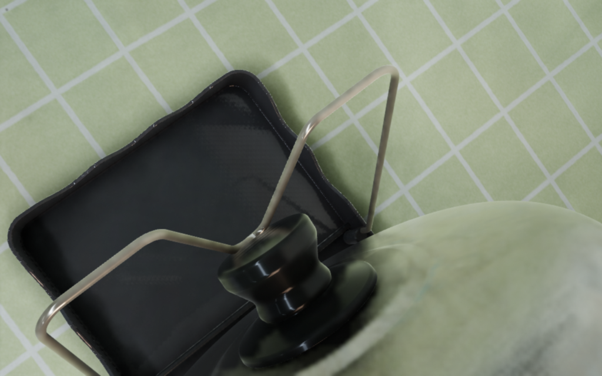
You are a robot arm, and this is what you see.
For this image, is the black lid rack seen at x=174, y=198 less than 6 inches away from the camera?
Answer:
no
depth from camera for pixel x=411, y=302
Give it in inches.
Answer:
Estimated at 7.9 inches.
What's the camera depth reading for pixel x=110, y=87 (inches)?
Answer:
That's 13.3 inches.
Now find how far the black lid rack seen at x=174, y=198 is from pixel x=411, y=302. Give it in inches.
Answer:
It comes to 6.6 inches.
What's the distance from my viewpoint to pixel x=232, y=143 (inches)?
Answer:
13.6 inches or so.
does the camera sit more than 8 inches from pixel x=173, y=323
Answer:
yes
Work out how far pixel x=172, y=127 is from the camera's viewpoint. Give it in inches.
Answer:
It's roughly 13.4 inches from the lens.
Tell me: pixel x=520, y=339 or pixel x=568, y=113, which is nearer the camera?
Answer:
It looks like pixel x=520, y=339 is nearer.
